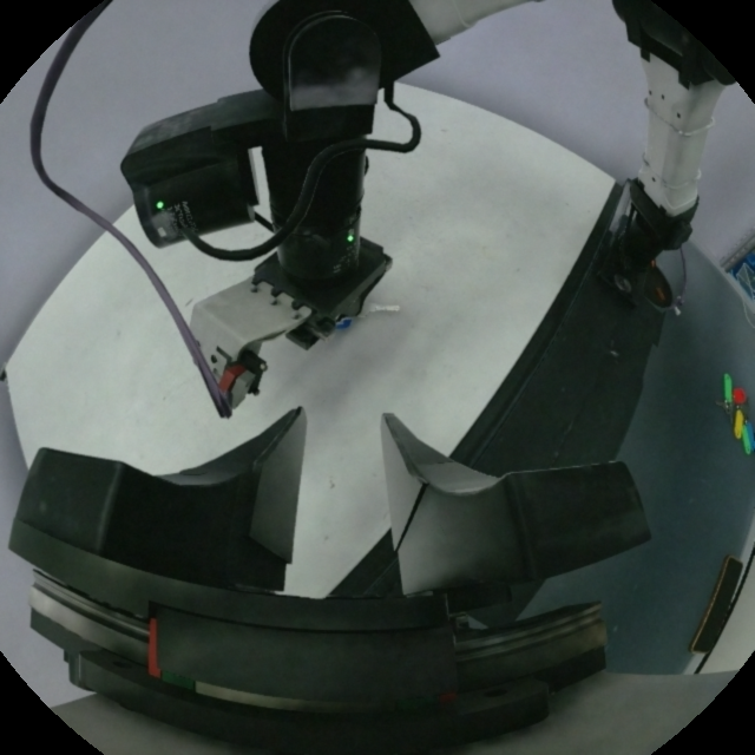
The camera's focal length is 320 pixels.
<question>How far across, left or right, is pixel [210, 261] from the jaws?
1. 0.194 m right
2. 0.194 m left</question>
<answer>2.</answer>
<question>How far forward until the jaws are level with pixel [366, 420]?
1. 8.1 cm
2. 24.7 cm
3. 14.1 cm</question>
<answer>1.</answer>
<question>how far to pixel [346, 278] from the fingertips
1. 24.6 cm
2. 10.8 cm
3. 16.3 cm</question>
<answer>2.</answer>
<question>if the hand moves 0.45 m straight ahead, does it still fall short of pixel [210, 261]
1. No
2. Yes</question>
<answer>1.</answer>
